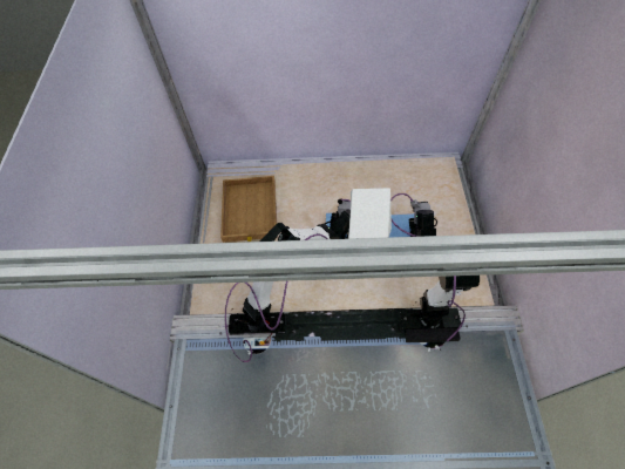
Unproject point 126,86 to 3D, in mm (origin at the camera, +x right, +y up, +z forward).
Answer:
(-539, 428, 1204)

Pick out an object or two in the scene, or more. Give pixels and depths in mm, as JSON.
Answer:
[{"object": "box", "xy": [251, 201], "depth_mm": 1796}]

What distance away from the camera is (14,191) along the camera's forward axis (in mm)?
738

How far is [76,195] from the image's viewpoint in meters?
0.933

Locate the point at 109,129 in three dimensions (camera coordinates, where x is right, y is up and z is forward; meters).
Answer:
(-0.534, 0.276, 1.097)

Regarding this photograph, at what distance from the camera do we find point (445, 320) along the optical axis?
1.462 metres

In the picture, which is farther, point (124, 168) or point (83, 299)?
point (124, 168)

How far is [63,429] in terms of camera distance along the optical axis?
2061 millimetres

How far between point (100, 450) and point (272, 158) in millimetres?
1626

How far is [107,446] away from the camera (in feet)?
6.613

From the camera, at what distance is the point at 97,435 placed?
204.2 cm

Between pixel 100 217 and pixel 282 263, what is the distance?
0.711 metres

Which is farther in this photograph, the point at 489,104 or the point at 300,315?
the point at 489,104

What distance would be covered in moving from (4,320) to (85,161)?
1.366ft

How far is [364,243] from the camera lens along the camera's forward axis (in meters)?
0.532

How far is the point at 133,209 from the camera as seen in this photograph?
122.2cm

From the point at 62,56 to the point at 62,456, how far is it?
1.938m

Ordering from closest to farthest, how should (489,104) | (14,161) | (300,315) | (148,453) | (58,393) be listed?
(14,161) < (300,315) < (489,104) < (148,453) < (58,393)
